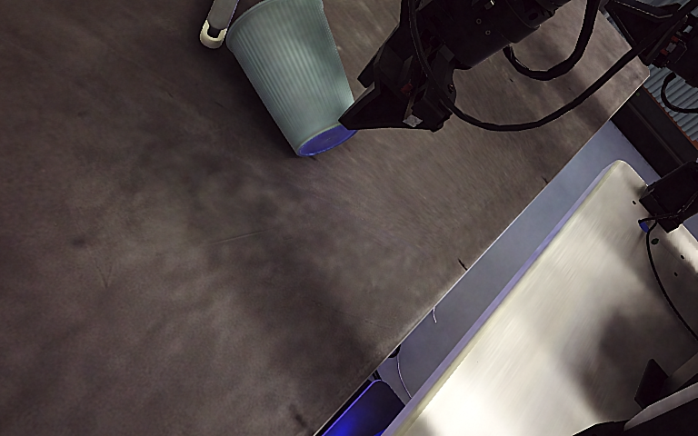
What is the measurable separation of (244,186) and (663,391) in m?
0.43

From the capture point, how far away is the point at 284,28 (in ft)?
1.44

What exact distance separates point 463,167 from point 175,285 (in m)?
0.34

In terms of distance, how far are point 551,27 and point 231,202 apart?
72.4 centimetres

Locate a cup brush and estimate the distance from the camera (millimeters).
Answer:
(217, 31), 485 millimeters

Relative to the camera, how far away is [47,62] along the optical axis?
0.39 m

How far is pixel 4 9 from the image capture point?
39.6 cm

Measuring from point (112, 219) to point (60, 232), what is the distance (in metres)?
0.03

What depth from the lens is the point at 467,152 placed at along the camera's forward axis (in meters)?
0.62

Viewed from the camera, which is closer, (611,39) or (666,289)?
(666,289)

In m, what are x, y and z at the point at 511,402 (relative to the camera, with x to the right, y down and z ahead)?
(0.126, 0.144, 0.464)

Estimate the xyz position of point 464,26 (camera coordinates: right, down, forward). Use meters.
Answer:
(0.070, -0.116, 0.361)

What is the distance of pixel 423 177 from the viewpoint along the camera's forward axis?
555mm

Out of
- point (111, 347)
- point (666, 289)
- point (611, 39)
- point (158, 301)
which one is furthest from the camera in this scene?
point (611, 39)

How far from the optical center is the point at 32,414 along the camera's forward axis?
286 millimetres

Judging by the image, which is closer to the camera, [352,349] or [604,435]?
[604,435]

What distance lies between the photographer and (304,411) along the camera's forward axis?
36.5 centimetres

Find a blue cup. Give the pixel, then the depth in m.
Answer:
[287,40], 0.438 m

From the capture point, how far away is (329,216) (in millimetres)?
462
